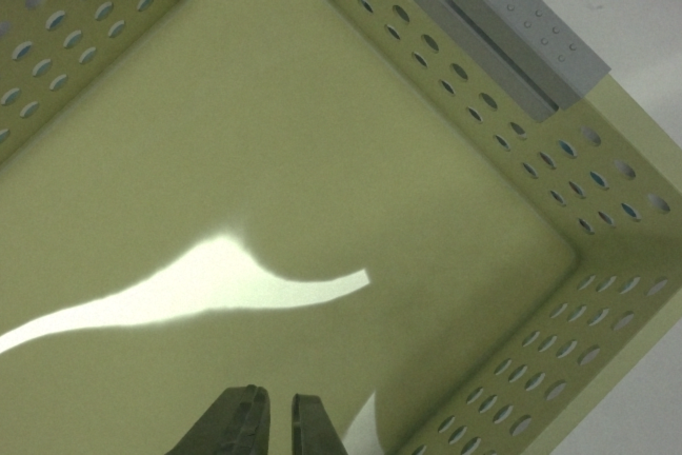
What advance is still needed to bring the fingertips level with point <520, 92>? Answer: Around 11.6 cm
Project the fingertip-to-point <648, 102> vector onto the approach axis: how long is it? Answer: Around 24.3 cm
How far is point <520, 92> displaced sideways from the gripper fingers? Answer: 7.4 cm to the right
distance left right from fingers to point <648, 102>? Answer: 18.8 cm to the right
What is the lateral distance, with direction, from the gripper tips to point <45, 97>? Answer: 9.5 cm to the left
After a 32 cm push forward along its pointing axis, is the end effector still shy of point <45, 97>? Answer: No
